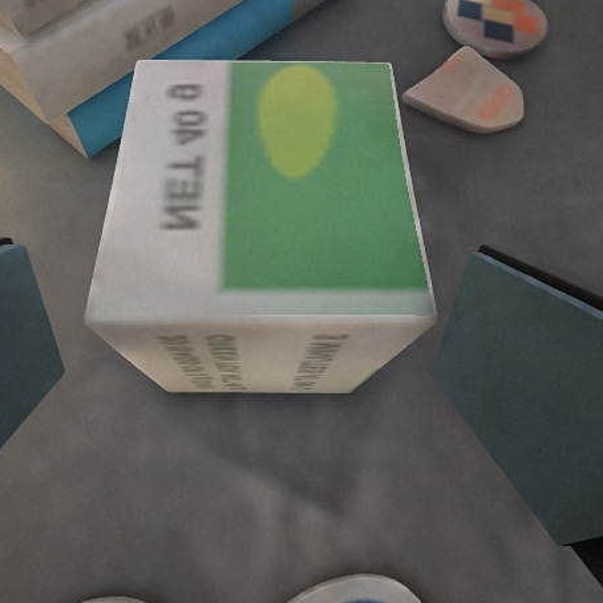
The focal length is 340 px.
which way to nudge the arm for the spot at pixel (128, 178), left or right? left
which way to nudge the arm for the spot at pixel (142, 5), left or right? left
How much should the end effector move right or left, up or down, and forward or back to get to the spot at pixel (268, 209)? 0.2 inches right, 0.7 inches up and 0.9 inches forward
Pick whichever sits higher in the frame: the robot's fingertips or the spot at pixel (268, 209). the spot at pixel (268, 209)
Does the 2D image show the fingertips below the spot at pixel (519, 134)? yes
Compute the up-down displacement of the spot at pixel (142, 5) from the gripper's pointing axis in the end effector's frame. 3.2 inches up
